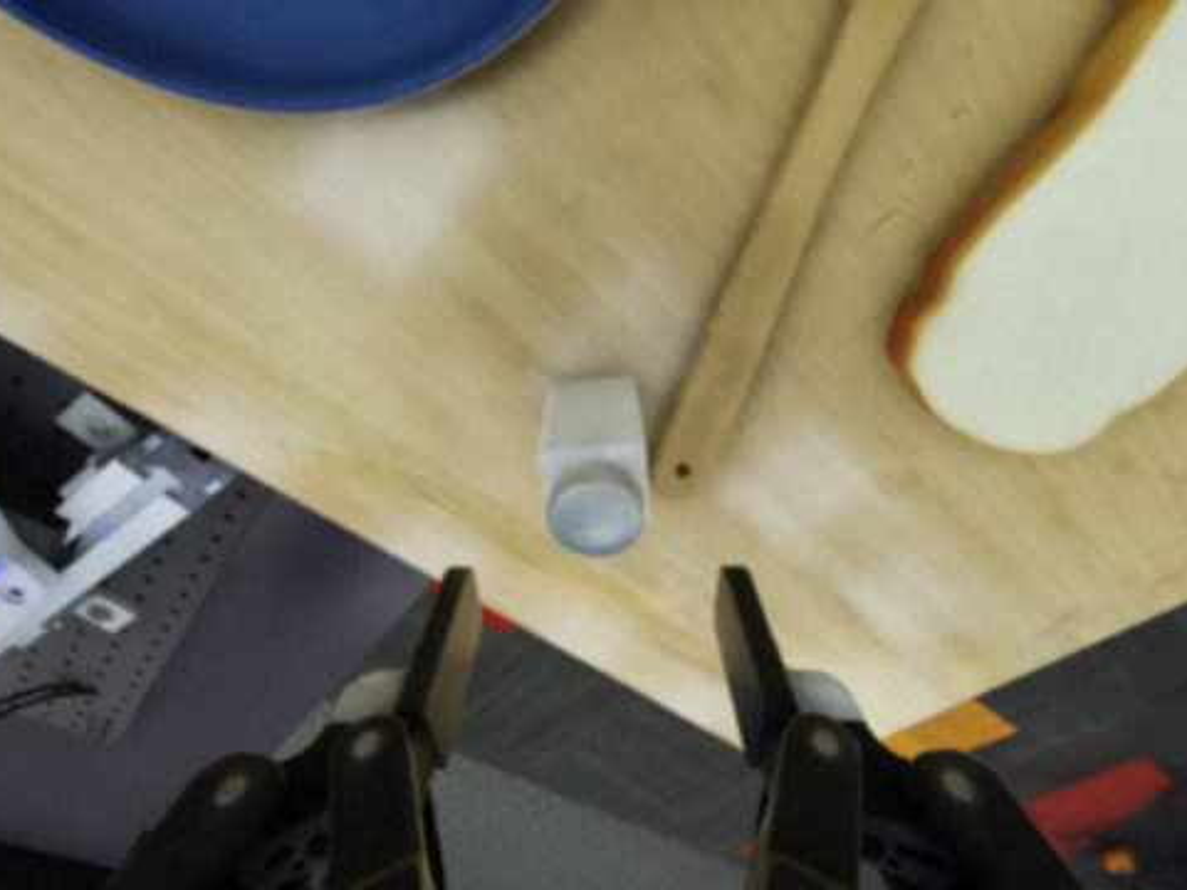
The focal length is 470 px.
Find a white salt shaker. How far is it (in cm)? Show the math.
Pixel: (574, 423)
Edges: (537, 453), (645, 448)
Size in the image = sqrt((645 - 537)**2 + (453 - 448)**2) = 108 px
Actual size ~ 3.5 cm
Depth = focal length * actual size / size in the image = 470 * 3.5 / 108 = 15.2 cm
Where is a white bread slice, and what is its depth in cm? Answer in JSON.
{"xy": [1116, 228], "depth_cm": 14.6}
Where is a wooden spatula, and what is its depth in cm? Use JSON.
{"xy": [837, 90], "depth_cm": 13.8}
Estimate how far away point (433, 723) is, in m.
0.090
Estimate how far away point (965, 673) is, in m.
0.293
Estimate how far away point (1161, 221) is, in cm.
14.5
